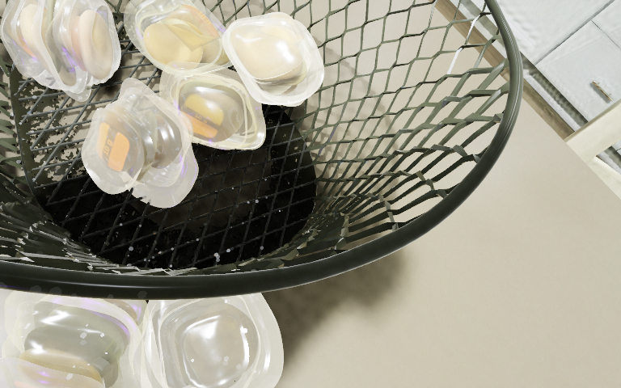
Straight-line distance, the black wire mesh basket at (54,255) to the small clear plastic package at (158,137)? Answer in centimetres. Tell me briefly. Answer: Approximately 6.3 cm.
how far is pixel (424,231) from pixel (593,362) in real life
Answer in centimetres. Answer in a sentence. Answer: It's about 21.9 cm.
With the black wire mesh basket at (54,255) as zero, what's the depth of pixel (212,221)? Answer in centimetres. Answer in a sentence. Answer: I'd say 8.3 cm.
